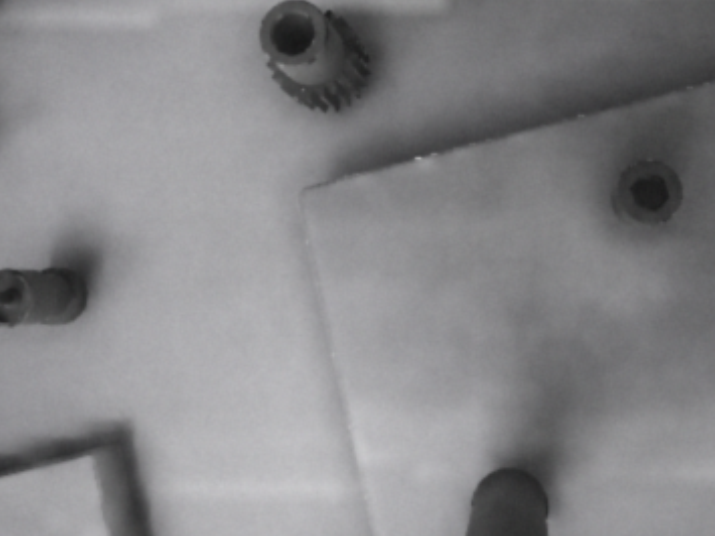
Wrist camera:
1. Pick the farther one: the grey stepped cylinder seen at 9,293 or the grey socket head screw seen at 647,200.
the grey stepped cylinder
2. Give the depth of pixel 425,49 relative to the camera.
132 mm
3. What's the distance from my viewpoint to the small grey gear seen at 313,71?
124 mm
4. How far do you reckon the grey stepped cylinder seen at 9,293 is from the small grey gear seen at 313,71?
88 mm
